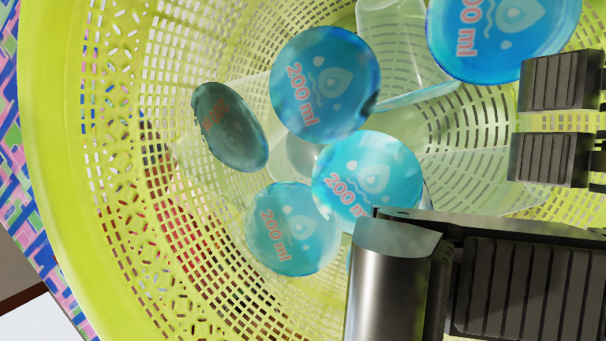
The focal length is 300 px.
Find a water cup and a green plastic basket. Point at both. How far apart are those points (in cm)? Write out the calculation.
Water cup: at (360, 180), depth ~ 19.3 cm
Green plastic basket: at (49, 73), depth ~ 14.5 cm
Gap in the image plane ~ 16.9 cm
Depth gap = 19.3 - 14.5 = 4.8 cm
Straight-line distance = sqrt(gap in the image plane**2 + depth gap**2) = sqrt(16.9**2 + 4.8**2) = 17.6 cm
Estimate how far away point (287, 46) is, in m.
0.19
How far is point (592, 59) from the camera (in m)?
0.11
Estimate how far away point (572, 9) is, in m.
0.15
